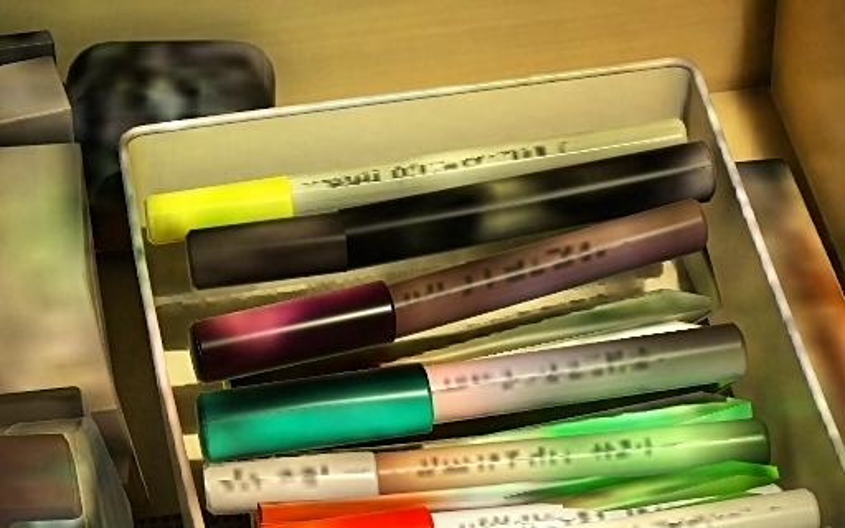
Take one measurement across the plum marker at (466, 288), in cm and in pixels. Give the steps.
True span ≈ 13.3 cm
Endpoints: (189, 357), (707, 229)
Span in the image = √((707 − 189)² + (357 − 229)²) = 534 px
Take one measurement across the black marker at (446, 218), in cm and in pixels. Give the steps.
True span ≈ 13.5 cm
Endpoints: (186, 265), (716, 171)
Span in the image = √((716 − 186)² + (265 − 171)²) = 538 px
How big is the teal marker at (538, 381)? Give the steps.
True span ≈ 13.4 cm
Endpoints: (197, 428), (747, 353)
Span in the image = √((747 − 197)² + (428 − 353)²) = 555 px
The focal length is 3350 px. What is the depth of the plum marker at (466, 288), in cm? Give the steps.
Distance from the camera = focal length × true span ÷ span in the image = 3350 × 13.3 ÷ 534 = 83.4 cm
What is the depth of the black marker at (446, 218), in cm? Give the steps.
Distance from the camera = focal length × true span ÷ span in the image = 3350 × 13.5 ÷ 538 = 84.1 cm
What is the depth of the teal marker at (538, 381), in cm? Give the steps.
Distance from the camera = focal length × true span ÷ span in the image = 3350 × 13.4 ÷ 555 = 80.9 cm
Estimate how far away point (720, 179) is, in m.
0.860
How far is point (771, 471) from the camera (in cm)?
81.5
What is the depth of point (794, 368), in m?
0.804
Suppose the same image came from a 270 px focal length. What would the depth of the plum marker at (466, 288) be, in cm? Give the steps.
Distance from the camera = focal length × true span ÷ span in the image = 270 × 13.3 ÷ 534 = 6.7 cm
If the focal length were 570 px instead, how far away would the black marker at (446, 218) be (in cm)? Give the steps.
Distance from the camera = focal length × true span ÷ span in the image = 570 × 13.5 ÷ 538 = 14.3 cm
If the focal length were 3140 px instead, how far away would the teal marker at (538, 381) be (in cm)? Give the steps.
Distance from the camera = focal length × true span ÷ span in the image = 3140 × 13.4 ÷ 555 = 75.8 cm
